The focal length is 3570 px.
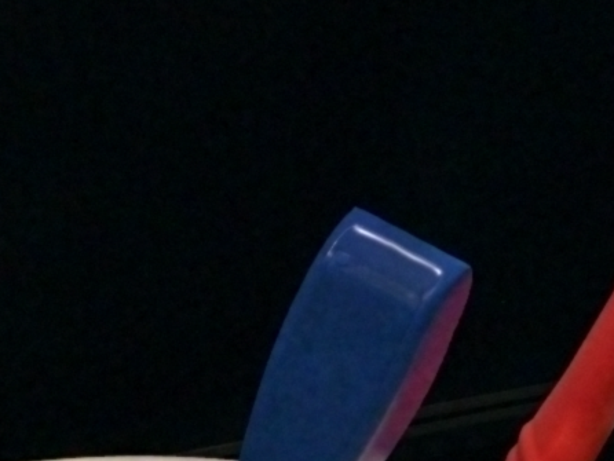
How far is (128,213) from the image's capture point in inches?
34.34

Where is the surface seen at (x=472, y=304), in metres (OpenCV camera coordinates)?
(0.044, 0.020, 0.956)

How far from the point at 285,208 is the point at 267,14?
0.051 meters

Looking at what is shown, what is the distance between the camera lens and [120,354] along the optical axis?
880 mm

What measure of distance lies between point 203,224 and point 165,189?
0.053ft

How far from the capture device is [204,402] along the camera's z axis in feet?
2.972

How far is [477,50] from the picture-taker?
3.074 ft

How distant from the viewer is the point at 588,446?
48.9cm

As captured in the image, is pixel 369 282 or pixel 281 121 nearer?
pixel 369 282

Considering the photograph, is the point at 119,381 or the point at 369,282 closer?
the point at 369,282

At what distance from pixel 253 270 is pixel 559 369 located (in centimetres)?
12.4

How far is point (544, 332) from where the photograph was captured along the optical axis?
0.980 m

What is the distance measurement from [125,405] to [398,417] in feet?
1.452

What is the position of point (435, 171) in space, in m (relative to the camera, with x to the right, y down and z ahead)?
(0.034, -0.016, 0.936)

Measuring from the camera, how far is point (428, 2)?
3.026 feet

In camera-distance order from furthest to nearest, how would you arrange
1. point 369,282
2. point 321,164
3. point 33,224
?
point 321,164 → point 33,224 → point 369,282

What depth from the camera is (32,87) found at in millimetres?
845

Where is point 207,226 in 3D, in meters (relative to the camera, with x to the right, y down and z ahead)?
(-0.025, -0.001, 0.889)

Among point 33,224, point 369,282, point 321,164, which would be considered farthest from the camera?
point 321,164

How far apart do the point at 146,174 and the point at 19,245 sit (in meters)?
0.040

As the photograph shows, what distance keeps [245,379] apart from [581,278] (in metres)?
0.118

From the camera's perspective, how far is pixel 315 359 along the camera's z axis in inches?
17.36

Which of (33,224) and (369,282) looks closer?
(369,282)
